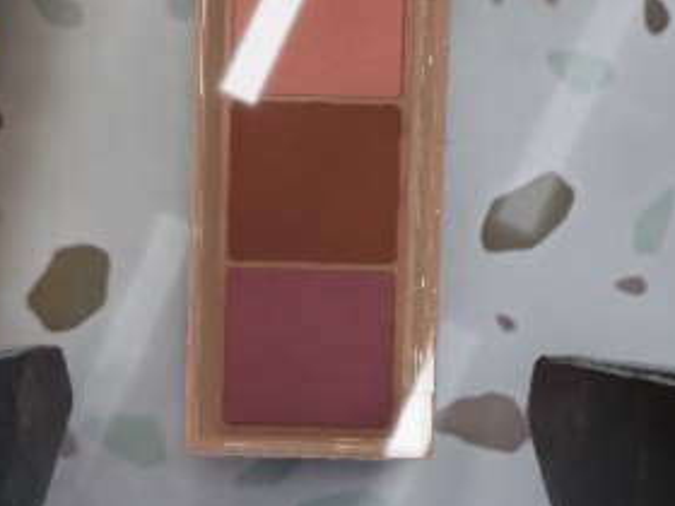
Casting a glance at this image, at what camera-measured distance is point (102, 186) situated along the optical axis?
5.54 inches

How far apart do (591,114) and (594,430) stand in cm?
8.1

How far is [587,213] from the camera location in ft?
0.493

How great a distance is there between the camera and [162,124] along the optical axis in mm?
141

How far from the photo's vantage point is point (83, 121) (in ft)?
0.459

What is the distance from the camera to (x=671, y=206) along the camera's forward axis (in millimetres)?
152

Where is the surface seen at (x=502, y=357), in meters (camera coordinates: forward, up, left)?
(0.150, -0.021, -0.033)

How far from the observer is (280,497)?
0.147m

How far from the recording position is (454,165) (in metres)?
0.147

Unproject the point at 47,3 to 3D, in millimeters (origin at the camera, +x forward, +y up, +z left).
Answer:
(138, 48, 57)

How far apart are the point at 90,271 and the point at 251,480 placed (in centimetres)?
5.3

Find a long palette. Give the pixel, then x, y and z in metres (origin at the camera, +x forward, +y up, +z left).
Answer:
(338,136), at (0.134, 0.021, 0.000)

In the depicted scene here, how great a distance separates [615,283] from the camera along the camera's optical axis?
0.151 m

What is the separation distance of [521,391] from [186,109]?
8.8 centimetres
